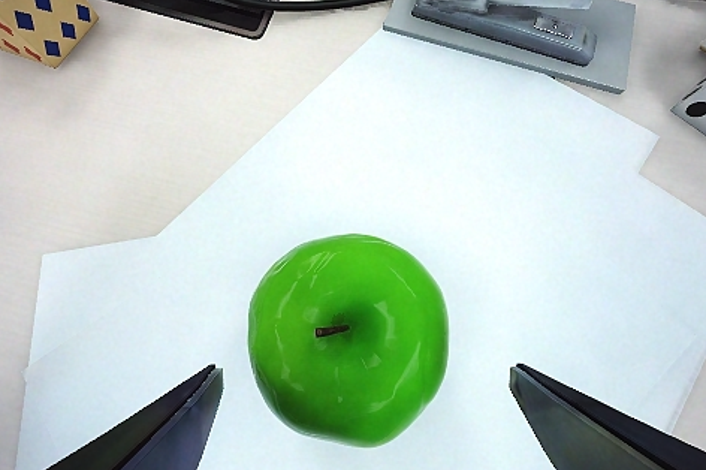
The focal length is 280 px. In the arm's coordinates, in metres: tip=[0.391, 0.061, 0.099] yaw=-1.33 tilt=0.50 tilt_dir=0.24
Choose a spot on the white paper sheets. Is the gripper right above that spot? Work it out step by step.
White paper sheets: pixel (63, 286)
Where the gripper would land: (347, 364)
Error right in the image ≈ -0.165 m
Error up in the image ≈ 0.042 m
Image right, in the arm's axes = (cos(yaw), sin(yaw)) = (cos(-1.33), sin(-1.33)) = (0.238, -0.971)
Image up, in the arm's axes = (-sin(yaw), cos(yaw)) = (0.971, 0.238)
Move = error right × image right + error up × image up = -0.165 × (0.238, -0.971) + 0.042 × (0.971, 0.238) = (0.002, 0.170) m
Target = tip + move = (0.391, 0.061) + (0.002, 0.170) = (0.393, 0.231) m
Length of the move = √(0.002² + 0.170²) = 0.170 m
Lined up (within 0.02 m)? 0.170 ≥ 0.02, so no
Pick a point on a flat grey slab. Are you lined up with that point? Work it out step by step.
Flat grey slab: pixel (619, 15)
Where the gripper would land: (347, 364)
Error right in the image ≈ 0.216 m
Error up in the image ≈ 0.250 m
Image right, in the arm's axes = (cos(yaw), sin(yaw)) = (cos(-1.33), sin(-1.33)) = (0.238, -0.971)
Image up, in the arm's axes = (-sin(yaw), cos(yaw)) = (0.971, 0.238)
Move = error right × image right + error up × image up = 0.216 × (0.238, -0.971) + 0.250 × (0.971, 0.238) = (0.294, -0.150) m
Target = tip + move = (0.391, 0.061) + (0.294, -0.150) = (0.685, -0.089) m
Length of the move = √(0.294² + (-0.150)²) = 0.330 m
Lined up (within 0.02 m)? 0.330 ≥ 0.02, so no
